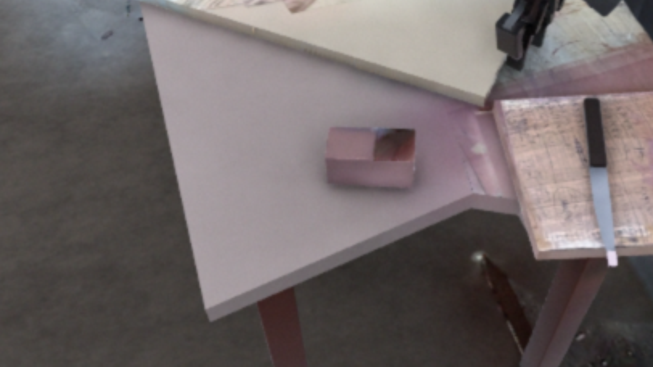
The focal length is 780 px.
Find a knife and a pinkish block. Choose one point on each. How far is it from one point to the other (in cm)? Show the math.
Knife: pixel (608, 235), depth ≈ 78.3 cm
Pinkish block: pixel (356, 166), depth ≈ 83.5 cm
Gap in the image plane ≈ 26.1 cm
Depth gap = 83.5 − 78.3 = 5.2 cm
Total distance = √(gap in the image plane² + depth gap²) = √(26.1² + 5.2²) = 26.6 cm
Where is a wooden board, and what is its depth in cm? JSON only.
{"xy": [557, 211], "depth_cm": 81.0}
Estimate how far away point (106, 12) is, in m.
2.284
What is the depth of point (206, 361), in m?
1.630
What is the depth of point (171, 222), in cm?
184.0
